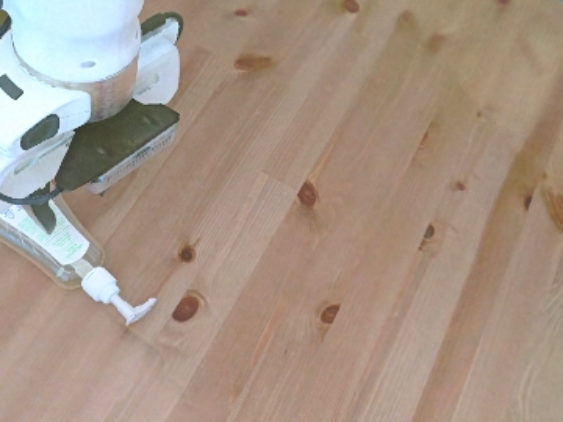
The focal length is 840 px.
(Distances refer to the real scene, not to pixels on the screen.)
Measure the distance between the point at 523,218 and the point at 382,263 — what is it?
18.6cm

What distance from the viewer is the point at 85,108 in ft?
1.856

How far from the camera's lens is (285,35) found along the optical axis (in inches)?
40.49

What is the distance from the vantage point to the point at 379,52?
3.438ft

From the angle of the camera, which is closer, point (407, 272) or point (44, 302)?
point (44, 302)

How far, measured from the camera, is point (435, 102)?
1023 mm

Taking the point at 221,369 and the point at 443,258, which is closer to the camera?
the point at 221,369

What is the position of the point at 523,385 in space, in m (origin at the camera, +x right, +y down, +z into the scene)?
(0.237, 0.172, 0.842)

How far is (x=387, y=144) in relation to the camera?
38.21 inches

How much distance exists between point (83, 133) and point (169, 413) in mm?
283

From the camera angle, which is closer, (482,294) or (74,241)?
(74,241)

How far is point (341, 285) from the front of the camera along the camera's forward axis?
856 millimetres

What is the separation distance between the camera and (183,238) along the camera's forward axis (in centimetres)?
84.3

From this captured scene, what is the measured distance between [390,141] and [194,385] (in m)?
0.378

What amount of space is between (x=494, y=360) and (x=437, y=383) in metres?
0.071

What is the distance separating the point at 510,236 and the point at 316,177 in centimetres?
22.2

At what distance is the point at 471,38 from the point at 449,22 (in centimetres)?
3.5

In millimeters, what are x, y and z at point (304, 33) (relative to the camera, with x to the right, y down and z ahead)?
(27, -217, 1037)

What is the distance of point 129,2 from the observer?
51.2 centimetres

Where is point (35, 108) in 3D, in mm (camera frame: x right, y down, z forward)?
(-163, -68, 547)

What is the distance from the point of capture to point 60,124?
56.5 centimetres
